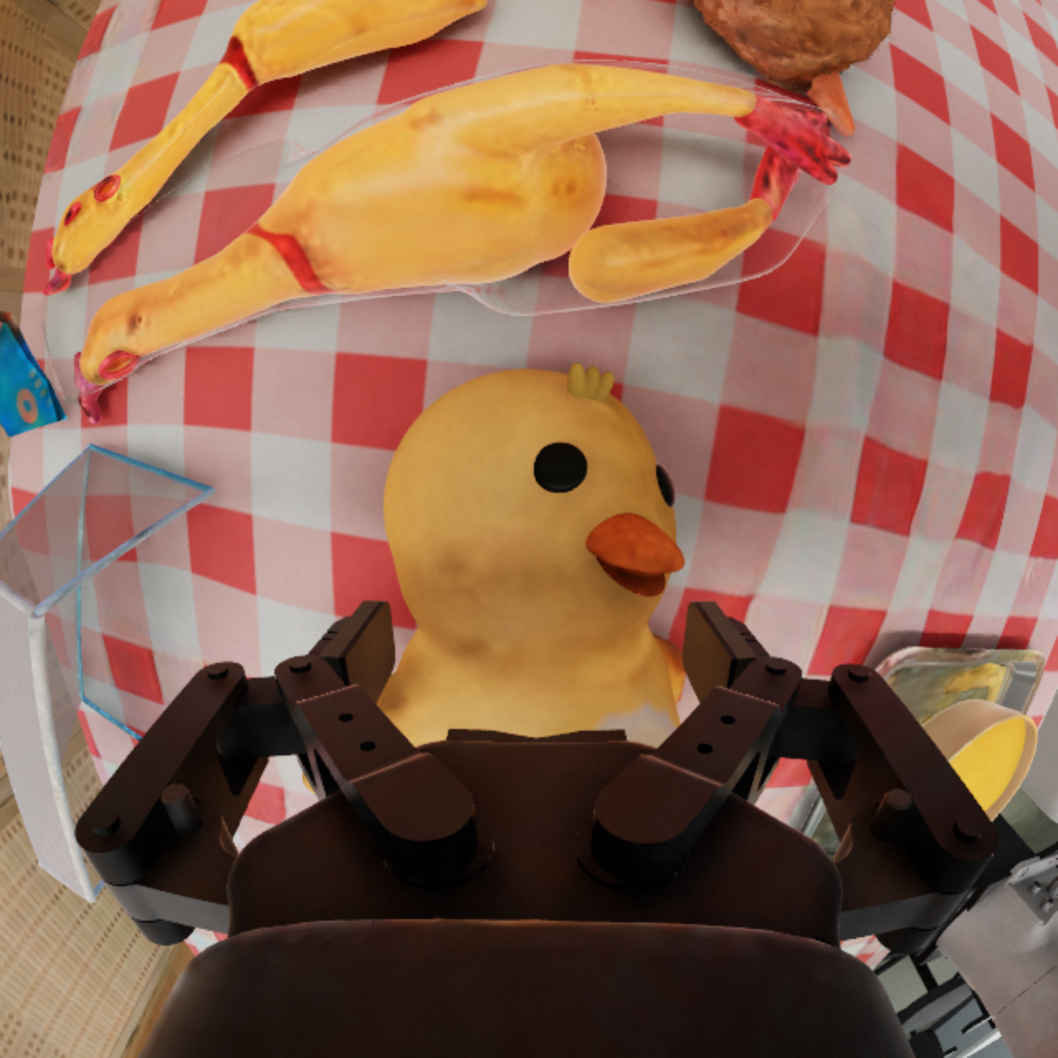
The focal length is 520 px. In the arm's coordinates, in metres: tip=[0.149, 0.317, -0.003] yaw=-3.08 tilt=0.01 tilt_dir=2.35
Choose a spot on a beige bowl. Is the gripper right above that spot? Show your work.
Beige bowl: pixel (949, 728)
Spot straight below the gripper: (538, 550)
Error right in the picture ≈ 0.229 m
Error up in the picture ≈ -0.093 m
Picture right, in the arm's axes = (cos(yaw), sin(yaw)) = (cos(-3.08), sin(-3.08)) = (-0.998, -0.062)
Picture up, in the arm's axes = (-sin(yaw), cos(yaw)) = (0.062, -0.998)
Move = error right × picture right + error up × picture up = 0.229 × (-0.998, -0.062) + (-0.093) × (0.062, -0.998) = (-0.234, 0.079) m
Goal = tip + move = (0.149, 0.317) + (-0.234, 0.079) = (-0.085, 0.396) m
Distance to move = √((-0.234)² + 0.079²) = 0.247 m
Lined up (within 0.02 m)? 0.247 ≥ 0.02, so no
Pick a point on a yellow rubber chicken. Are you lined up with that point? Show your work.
Yellow rubber chicken: pixel (268, 225)
Spot straight below the gripper: (538, 550)
Error right in the picture ≈ -0.086 m
Error up in the picture ≈ 0.127 m
Picture right, in the arm's axes = (cos(yaw), sin(yaw)) = (cos(-3.08), sin(-3.08)) = (-0.998, -0.062)
Picture up, in the arm's axes = (-sin(yaw), cos(yaw)) = (0.062, -0.998)
Move = error right × picture right + error up × picture up = -0.086 × (-0.998, -0.062) + 0.127 × (0.062, -0.998) = (0.094, -0.121) m
Goal = tip + move = (0.149, 0.317) + (0.094, -0.121) = (0.243, 0.196) m
Distance to move = √(0.094² + (-0.121)²) = 0.153 m
Lined up (within 0.02 m)? 0.153 ≥ 0.02, so no
